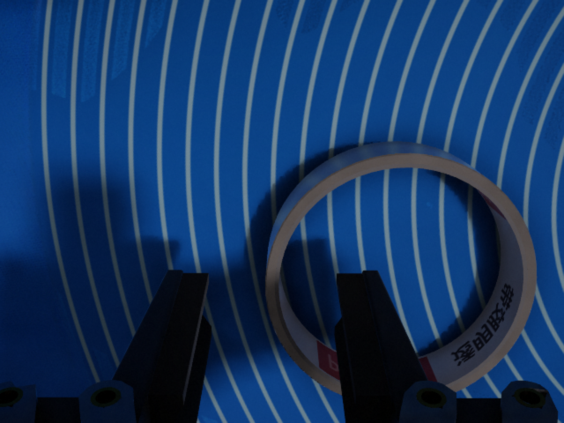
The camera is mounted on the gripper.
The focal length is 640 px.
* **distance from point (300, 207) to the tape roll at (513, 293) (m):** 0.076
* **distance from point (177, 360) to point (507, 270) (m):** 0.121
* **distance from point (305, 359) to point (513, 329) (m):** 0.067
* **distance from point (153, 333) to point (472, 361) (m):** 0.112
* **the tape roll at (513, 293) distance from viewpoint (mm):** 209
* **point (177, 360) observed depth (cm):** 14.9
